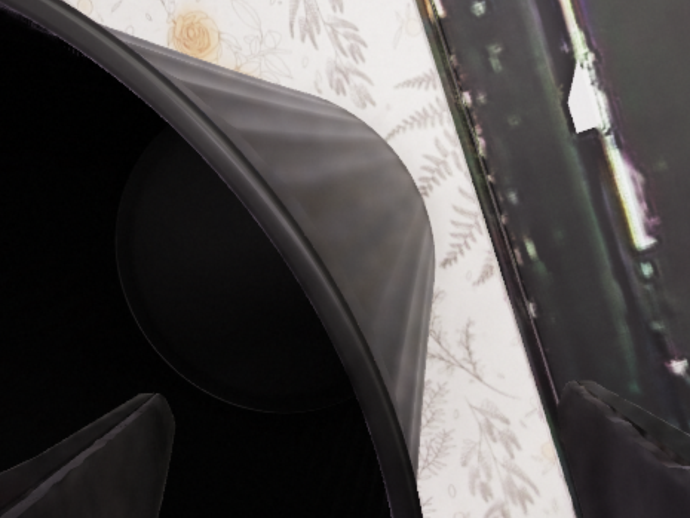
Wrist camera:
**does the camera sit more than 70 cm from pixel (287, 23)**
No.

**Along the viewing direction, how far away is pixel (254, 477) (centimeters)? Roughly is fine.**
Approx. 36 cm.

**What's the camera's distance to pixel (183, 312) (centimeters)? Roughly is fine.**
Approx. 42 cm.

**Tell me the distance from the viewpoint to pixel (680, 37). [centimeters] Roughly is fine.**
Approx. 34 cm.

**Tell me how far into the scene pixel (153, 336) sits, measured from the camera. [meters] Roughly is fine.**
Approx. 0.43 m.

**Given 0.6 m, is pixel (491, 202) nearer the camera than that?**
Yes.

